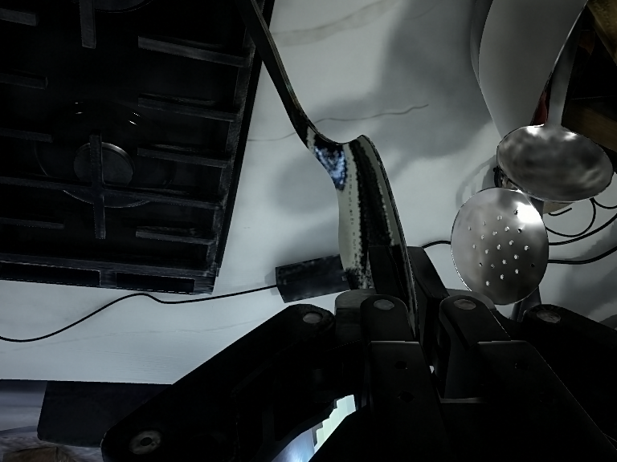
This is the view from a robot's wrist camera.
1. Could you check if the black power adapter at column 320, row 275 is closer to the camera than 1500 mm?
yes
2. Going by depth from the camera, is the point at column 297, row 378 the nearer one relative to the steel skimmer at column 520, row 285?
yes
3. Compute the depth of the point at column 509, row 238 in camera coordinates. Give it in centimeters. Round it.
I'd estimate 37 cm.
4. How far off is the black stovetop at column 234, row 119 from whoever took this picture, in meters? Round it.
It's roughly 0.47 m from the lens.
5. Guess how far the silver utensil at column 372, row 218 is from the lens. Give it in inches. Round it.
Its depth is about 7 in.
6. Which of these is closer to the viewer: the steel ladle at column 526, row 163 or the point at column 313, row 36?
It looks like the steel ladle at column 526, row 163 is nearer.
